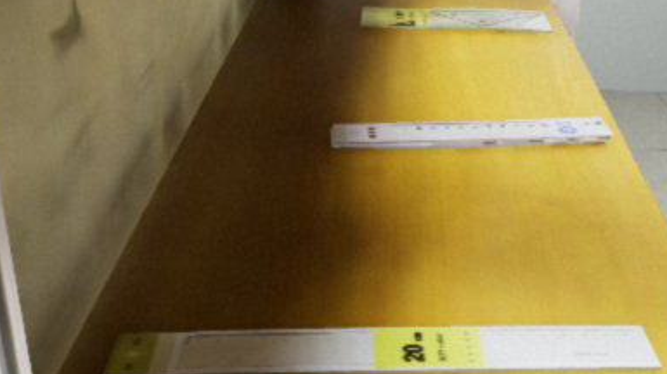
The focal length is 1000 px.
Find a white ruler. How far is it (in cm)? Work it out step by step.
Location: (591, 125)
Edges: (334, 135), (607, 127)
Apparent size = sqrt((607 - 334)^2 + (135 - 127)^2) = 273 px
Actual size: about 19.4 cm
Depth = focal length * actual size / apparent size = 1000 * 19.4 / 273 = 71.1 cm
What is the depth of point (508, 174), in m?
0.652
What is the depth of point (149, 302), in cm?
49.4
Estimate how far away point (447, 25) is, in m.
0.966
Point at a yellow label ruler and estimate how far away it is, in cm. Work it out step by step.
Location: (338, 348)
Edges: (110, 355), (651, 346)
Apparent size = sqrt((651 - 110)^2 + (355 - 346)^2) = 541 px
Actual size: about 24.7 cm
Depth = focal length * actual size / apparent size = 1000 * 24.7 / 541 = 45.7 cm
